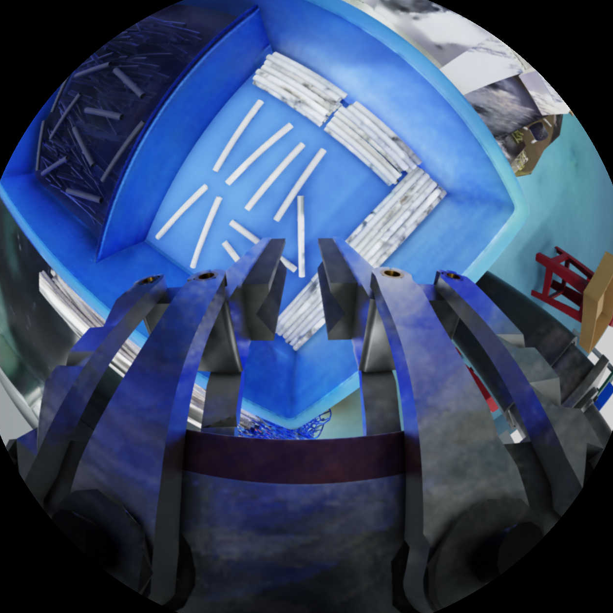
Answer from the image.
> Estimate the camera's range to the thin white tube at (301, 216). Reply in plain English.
The depth of the thin white tube at (301, 216) is 15.3 cm.
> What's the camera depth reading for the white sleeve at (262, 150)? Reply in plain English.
The distance from the camera to the white sleeve at (262, 150) comes out to 13.0 cm.
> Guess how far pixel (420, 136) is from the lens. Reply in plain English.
Relative to the camera, pixel (420, 136) sits at a depth of 9.7 cm.
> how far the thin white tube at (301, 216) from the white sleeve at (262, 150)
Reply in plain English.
Between the thin white tube at (301, 216) and the white sleeve at (262, 150), the distance is 5.6 cm.
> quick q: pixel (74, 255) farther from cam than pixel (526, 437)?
no
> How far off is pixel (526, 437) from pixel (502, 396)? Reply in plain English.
The distance separating pixel (502, 396) and pixel (526, 437) is roughly 7.6 cm.
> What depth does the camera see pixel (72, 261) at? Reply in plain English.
The z-distance from the camera to pixel (72, 261) is 8.8 cm.
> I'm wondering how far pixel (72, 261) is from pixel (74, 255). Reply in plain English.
A straight line from pixel (74, 255) to pixel (72, 261) would be 0.8 cm long.
